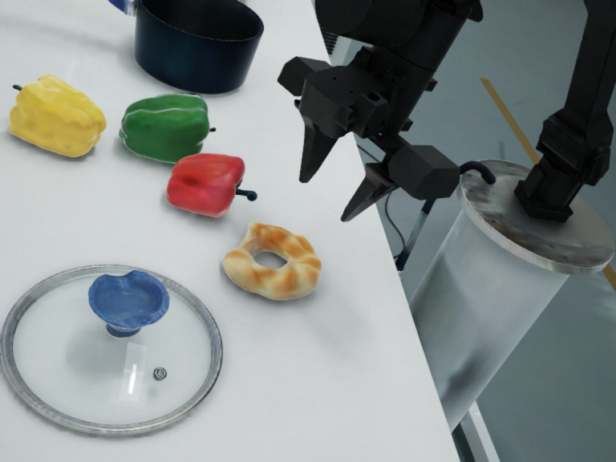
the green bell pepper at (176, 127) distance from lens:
71.9 cm
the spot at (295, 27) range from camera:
118.8 cm
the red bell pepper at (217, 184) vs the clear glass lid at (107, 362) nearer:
the clear glass lid
